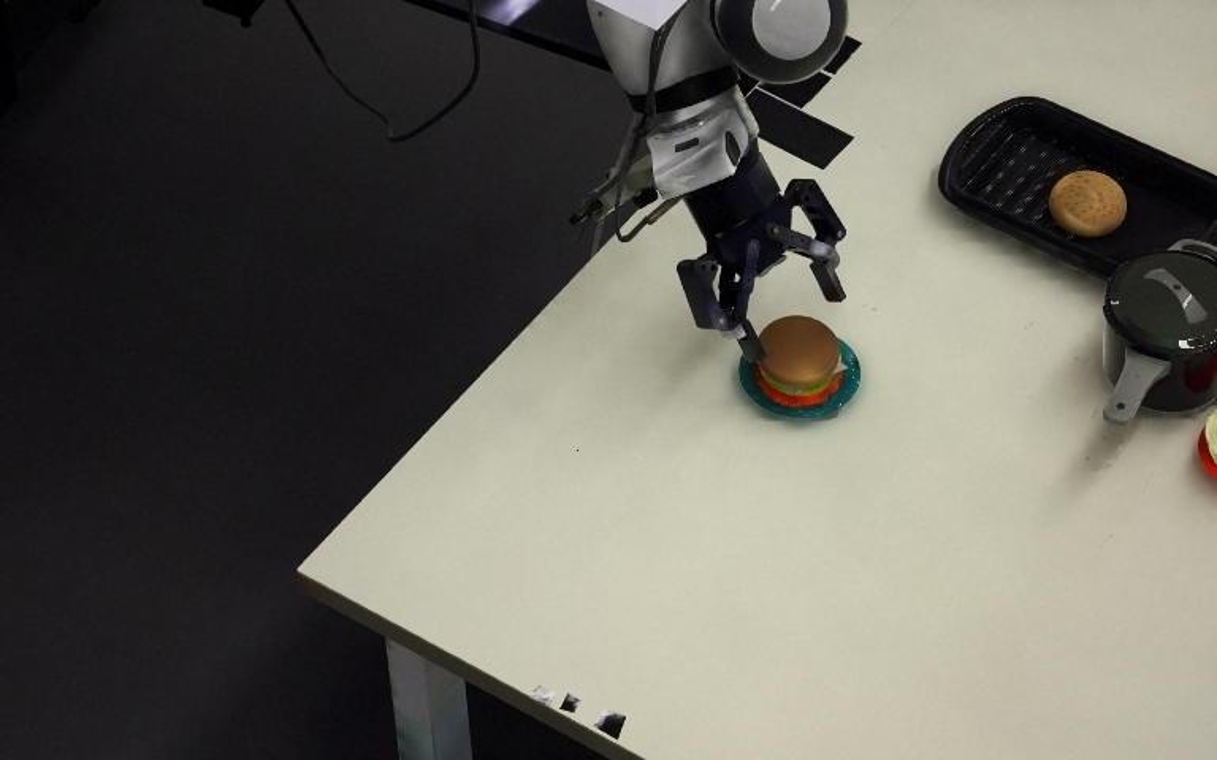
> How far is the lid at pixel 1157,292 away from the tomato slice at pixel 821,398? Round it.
0.3m
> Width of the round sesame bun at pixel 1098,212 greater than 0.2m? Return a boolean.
false
